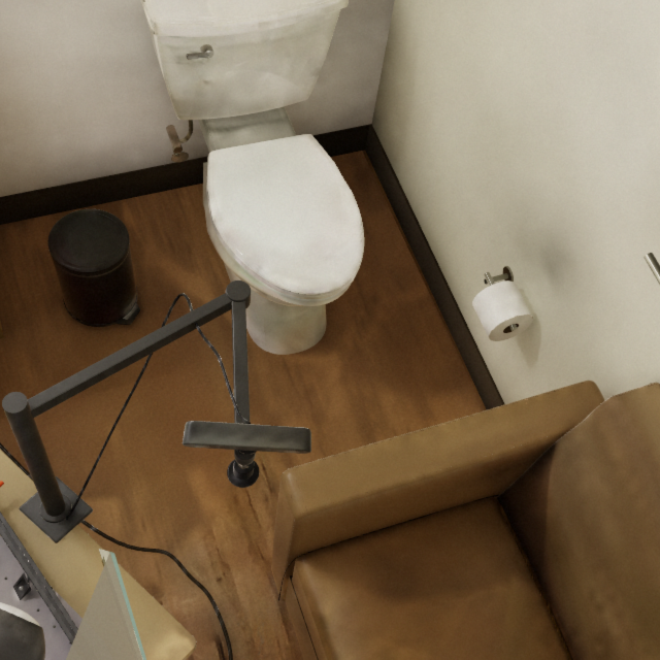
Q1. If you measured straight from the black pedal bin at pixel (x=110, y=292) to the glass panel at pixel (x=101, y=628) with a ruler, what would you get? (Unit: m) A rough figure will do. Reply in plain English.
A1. 2.2 meters

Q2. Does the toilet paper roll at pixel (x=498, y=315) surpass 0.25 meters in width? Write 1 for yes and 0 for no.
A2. 0

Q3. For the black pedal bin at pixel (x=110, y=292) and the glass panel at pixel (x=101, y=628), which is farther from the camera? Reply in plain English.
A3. I think the black pedal bin.

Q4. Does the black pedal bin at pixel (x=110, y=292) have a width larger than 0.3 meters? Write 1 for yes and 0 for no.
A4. 0

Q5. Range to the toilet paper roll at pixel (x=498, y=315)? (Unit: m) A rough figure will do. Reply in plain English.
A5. Roughly 2.4 meters.

